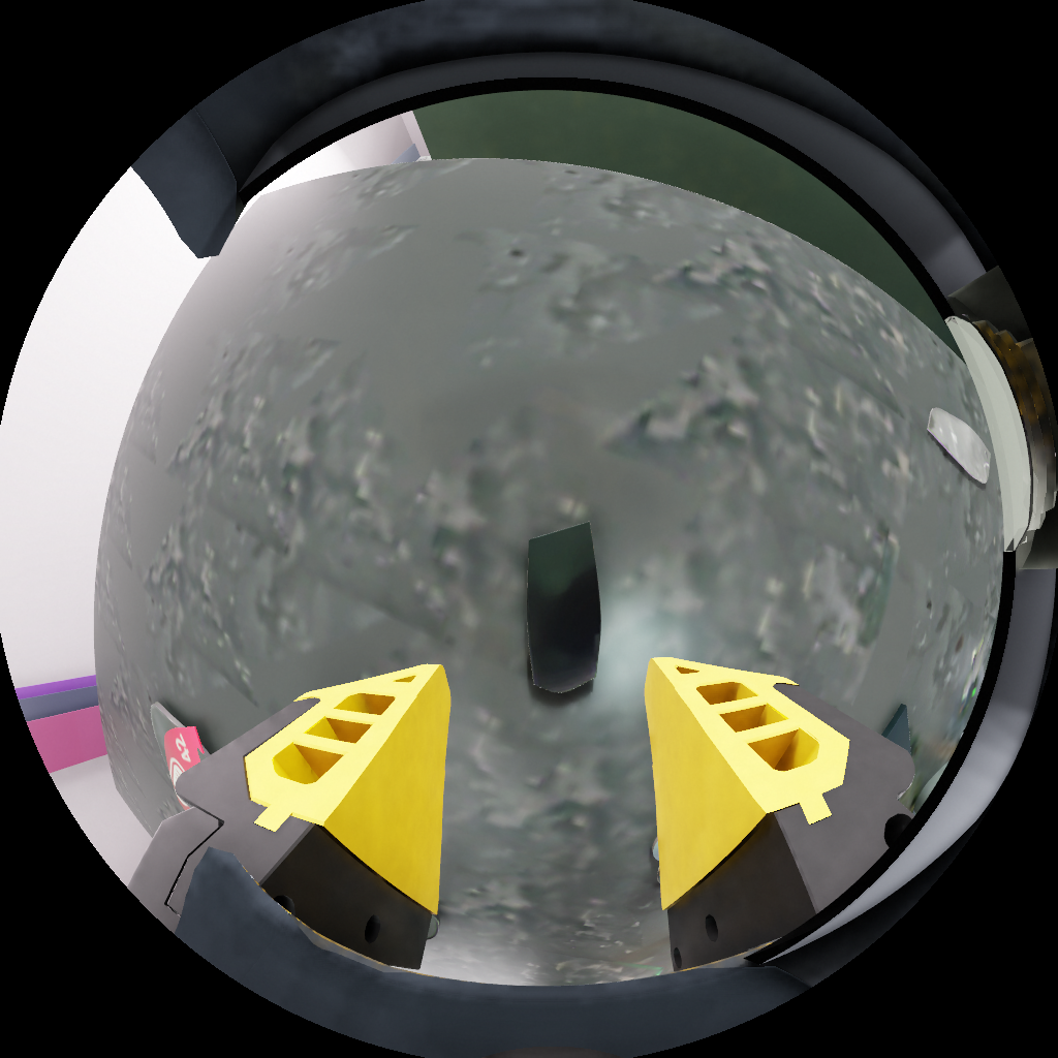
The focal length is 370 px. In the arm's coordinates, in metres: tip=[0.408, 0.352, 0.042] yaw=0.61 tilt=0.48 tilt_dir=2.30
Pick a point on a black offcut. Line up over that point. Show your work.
Black offcut: at (571, 615)
Spot straight below the gripper: (553, 643)
Error right in the picture ≈ 0.007 m
Error up in the picture ≈ 0.011 m
Picture right, in the arm's axes = (cos(yaw), sin(yaw)) = (cos(0.61), sin(0.61)) = (0.820, 0.573)
Picture up, in the arm's axes = (-sin(yaw), cos(yaw)) = (-0.573, 0.820)
Move = error right * picture right + error up * picture up = 0.007 * (0.820, 0.573) + 0.011 * (-0.573, 0.820) = (-0.001, 0.013) m
Goal = tip + move = (0.408, 0.352) + (-0.001, 0.013) = (0.407, 0.365) m
Distance to move = sqrt((-0.001)^2 + 0.013^2) = 0.013 m
Lined up already (within 0.02 m)? 0.013 < 0.02, so yes
